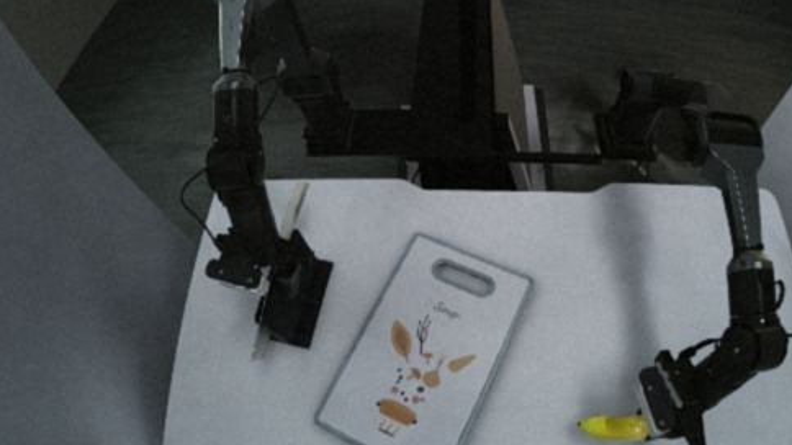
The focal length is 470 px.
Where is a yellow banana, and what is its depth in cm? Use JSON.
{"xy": [593, 424], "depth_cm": 58.3}
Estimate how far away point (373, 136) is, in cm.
92.9
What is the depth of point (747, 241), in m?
0.451
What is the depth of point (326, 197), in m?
0.862
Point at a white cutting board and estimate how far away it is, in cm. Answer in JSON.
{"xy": [416, 408], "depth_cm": 66.7}
